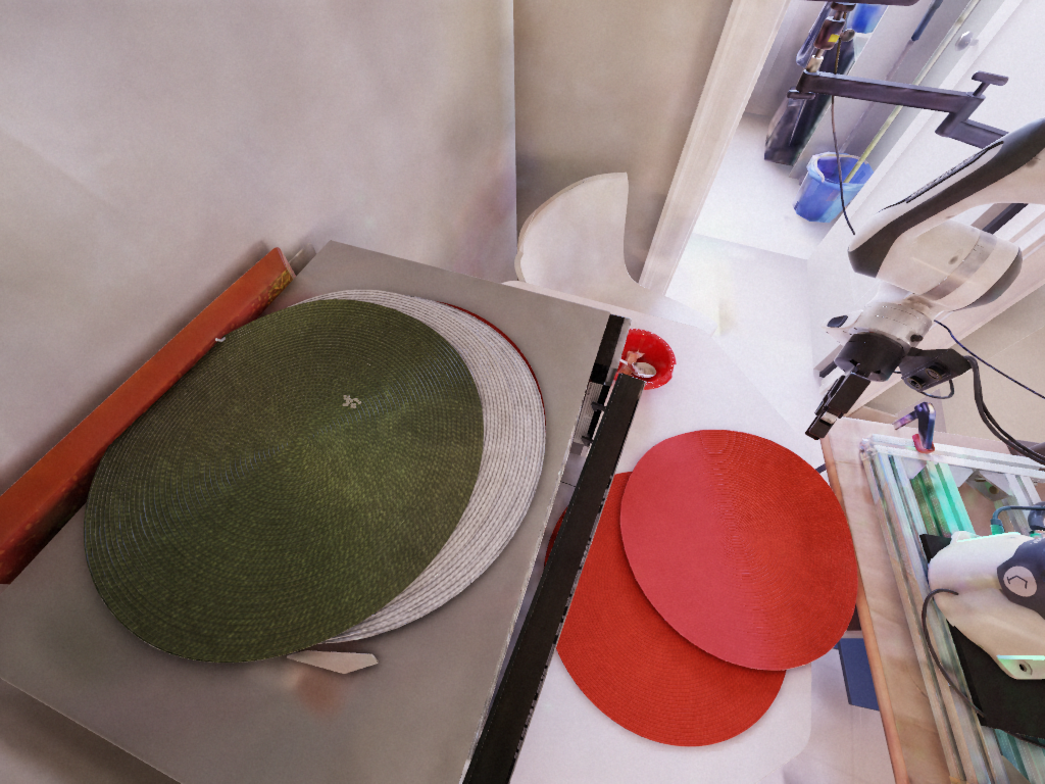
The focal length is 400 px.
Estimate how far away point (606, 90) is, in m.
1.025
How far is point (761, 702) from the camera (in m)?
0.543
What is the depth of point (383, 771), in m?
0.288
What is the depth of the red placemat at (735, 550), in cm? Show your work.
Actual size ≈ 36.9 cm
Endpoints: (634, 576), (846, 523)
Apparent size = √((846 - 634)² + (576 - 523)²) = 219 px
Depth = focal length × actual size / apparent size = 400 × 36.9 / 219 = 67.4 cm
